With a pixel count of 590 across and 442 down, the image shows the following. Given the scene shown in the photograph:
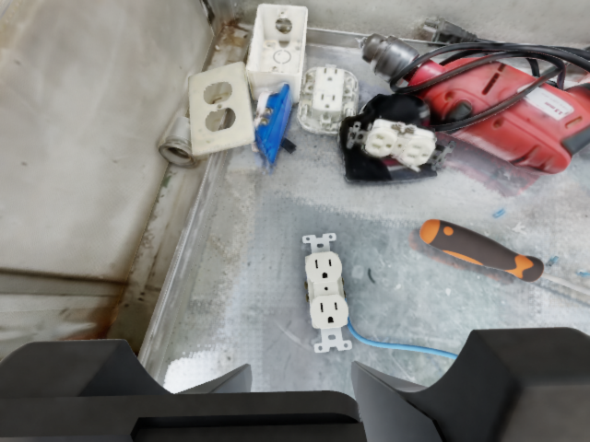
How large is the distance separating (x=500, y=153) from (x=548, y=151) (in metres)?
0.041

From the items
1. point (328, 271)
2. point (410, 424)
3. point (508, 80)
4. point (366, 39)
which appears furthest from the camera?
point (366, 39)

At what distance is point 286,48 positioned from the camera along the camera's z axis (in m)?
0.372

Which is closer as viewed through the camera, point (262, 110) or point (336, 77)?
point (262, 110)

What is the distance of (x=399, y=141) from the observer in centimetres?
29.2

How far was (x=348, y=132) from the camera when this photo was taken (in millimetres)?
318

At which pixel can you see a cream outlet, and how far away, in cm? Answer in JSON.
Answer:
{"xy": [411, 150], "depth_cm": 29.6}

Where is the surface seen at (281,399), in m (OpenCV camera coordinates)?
(-0.002, 0.024, 0.037)

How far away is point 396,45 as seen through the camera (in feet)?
0.991

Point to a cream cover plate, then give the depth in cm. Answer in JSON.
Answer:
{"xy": [237, 133], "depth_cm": 29.8}

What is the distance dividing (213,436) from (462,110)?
33.6cm

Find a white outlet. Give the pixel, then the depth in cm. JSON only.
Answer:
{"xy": [336, 90], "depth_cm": 32.7}

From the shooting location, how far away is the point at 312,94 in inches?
13.30

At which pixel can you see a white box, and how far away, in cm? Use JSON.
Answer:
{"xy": [272, 62], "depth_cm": 36.4}

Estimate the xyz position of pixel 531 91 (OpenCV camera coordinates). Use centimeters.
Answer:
(23.3, -12.8, 27.4)

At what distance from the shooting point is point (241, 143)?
0.294m

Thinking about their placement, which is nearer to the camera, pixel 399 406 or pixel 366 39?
pixel 399 406

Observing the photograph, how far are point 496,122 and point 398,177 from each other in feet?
0.353

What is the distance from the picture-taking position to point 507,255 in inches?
10.22

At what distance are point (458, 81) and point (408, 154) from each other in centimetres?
8.6

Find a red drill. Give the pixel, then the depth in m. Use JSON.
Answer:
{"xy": [517, 127], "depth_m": 0.280}

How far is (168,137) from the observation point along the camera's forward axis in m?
0.304
